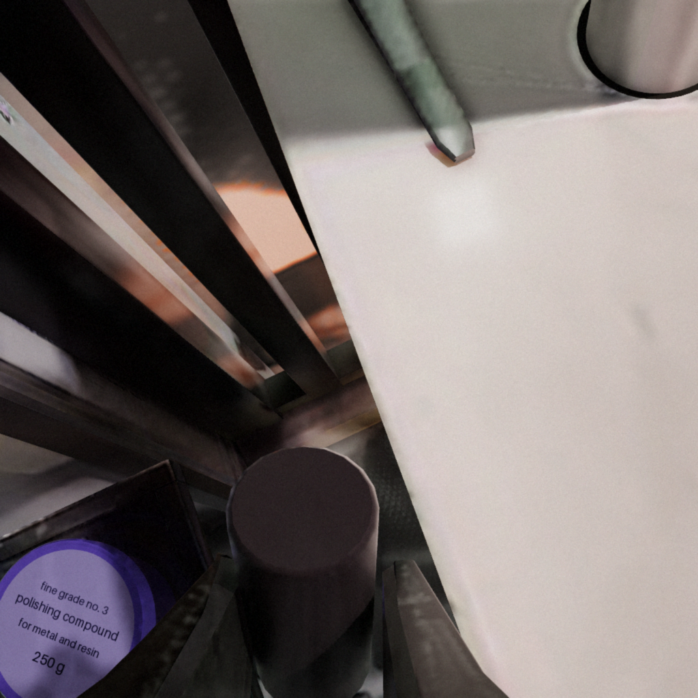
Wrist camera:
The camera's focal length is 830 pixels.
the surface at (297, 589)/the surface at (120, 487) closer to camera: The surface at (297, 589).
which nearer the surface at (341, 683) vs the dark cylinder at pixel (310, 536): The dark cylinder at pixel (310, 536).
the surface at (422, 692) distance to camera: 3 inches.
